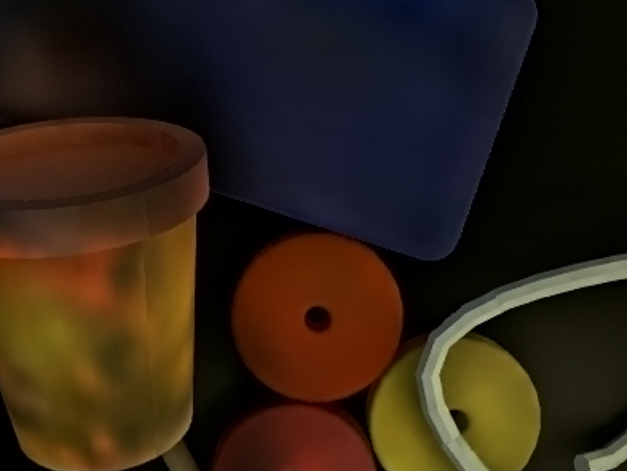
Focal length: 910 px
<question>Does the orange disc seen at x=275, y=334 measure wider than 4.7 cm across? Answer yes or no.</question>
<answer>No</answer>
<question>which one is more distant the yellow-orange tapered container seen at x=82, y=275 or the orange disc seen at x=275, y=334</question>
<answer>orange disc</answer>
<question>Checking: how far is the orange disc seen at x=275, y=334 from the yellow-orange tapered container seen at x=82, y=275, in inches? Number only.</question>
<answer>2.2</answer>
